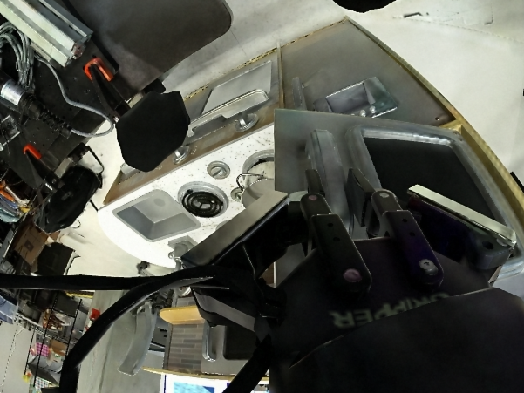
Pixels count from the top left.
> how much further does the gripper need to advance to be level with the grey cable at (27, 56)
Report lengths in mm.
109 mm
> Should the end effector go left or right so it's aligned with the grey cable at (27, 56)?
left
